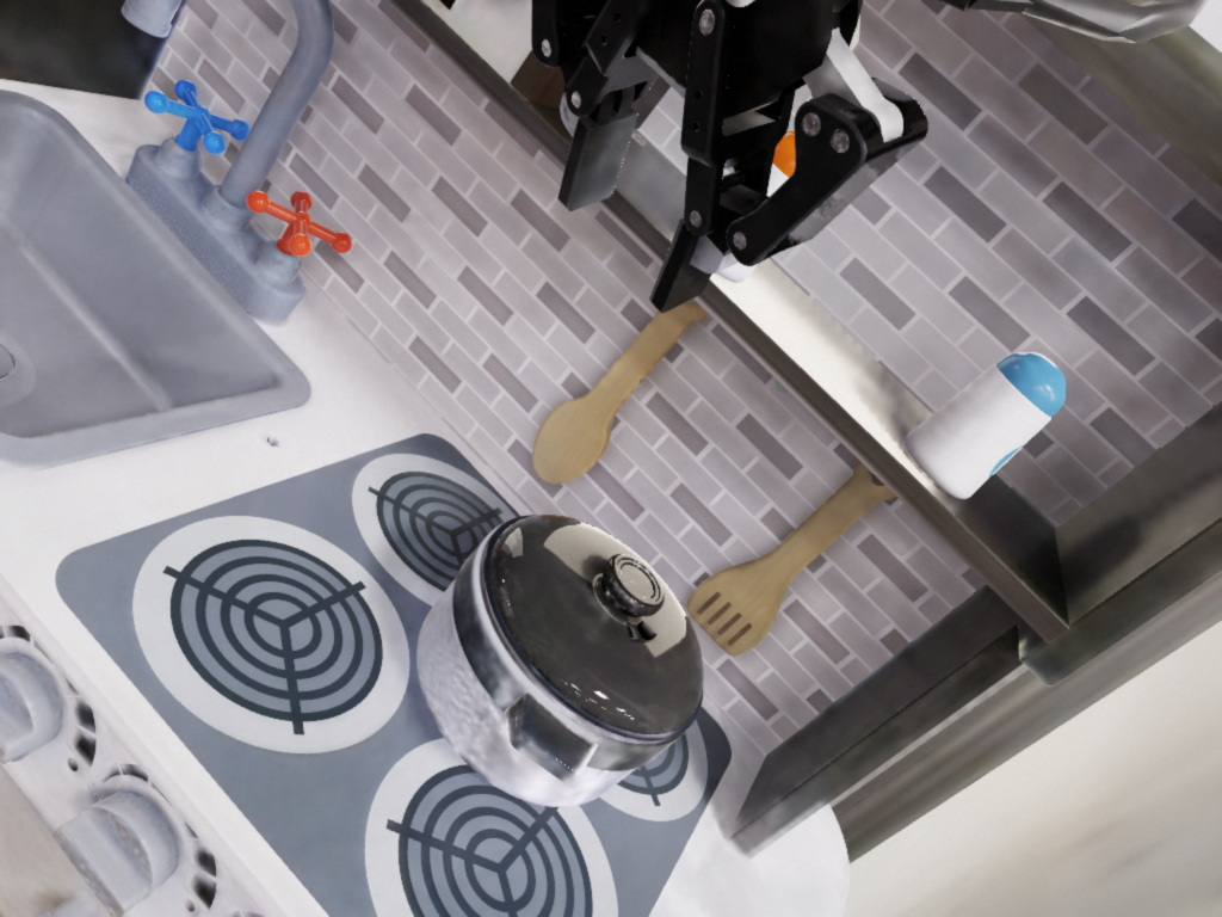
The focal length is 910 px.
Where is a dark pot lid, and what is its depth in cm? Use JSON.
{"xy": [587, 638], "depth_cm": 36.8}
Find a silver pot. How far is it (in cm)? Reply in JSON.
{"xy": [569, 759], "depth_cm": 34.3}
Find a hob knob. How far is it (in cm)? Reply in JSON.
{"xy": [131, 843], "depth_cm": 32.4}
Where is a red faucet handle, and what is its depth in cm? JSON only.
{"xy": [302, 223], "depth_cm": 49.7}
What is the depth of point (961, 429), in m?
0.344
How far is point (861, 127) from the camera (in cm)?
22.0
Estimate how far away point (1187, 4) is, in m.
0.123
